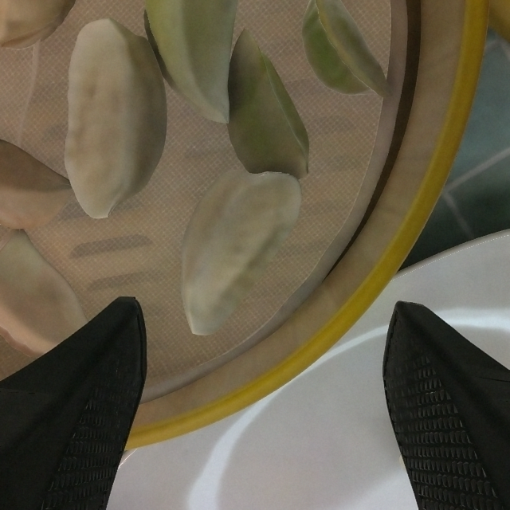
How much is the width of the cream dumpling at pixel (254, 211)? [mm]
32
